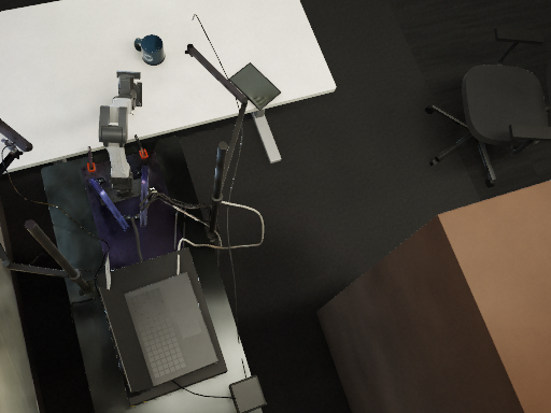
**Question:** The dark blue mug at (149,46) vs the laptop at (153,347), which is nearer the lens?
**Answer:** the laptop

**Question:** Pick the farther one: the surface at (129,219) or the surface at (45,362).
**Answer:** The surface at (45,362) is further.

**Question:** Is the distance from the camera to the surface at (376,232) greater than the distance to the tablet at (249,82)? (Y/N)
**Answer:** Y

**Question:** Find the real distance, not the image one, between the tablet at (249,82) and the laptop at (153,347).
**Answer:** It's about 1.22 m.

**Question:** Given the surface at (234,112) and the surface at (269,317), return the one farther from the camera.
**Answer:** The surface at (269,317), by depth.

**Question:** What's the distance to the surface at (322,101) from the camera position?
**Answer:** I'd say 3.55 m.

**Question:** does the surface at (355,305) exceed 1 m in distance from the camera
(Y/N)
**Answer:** Y

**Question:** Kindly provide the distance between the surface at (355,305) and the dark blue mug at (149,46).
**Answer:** roughly 1.41 m

